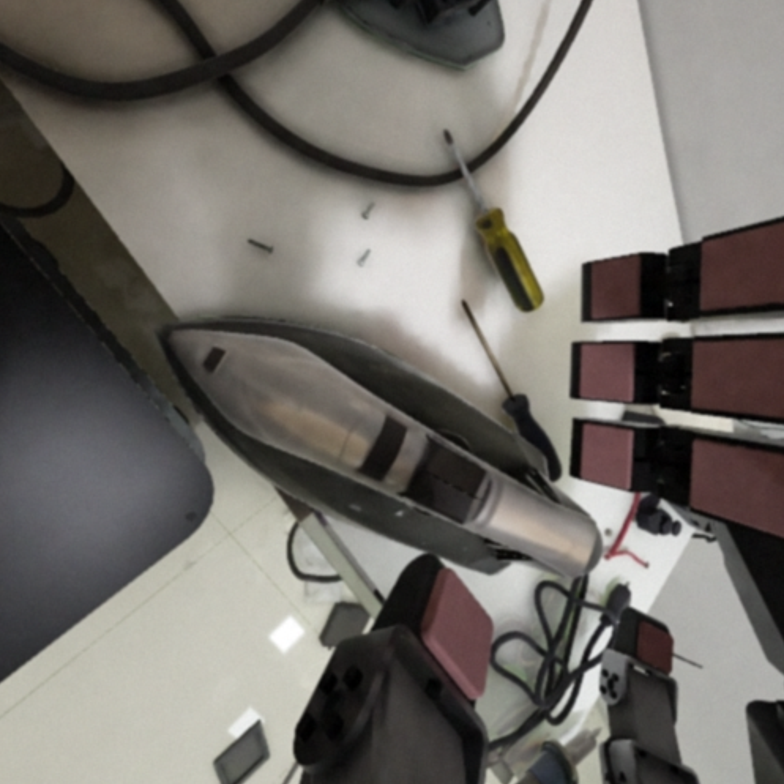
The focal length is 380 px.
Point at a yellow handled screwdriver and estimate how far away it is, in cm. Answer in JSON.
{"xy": [496, 227], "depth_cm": 28.7}
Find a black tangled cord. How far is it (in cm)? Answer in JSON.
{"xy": [608, 619], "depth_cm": 42.3}
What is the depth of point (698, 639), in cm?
95.3
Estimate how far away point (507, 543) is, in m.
0.17
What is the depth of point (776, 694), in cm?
84.4
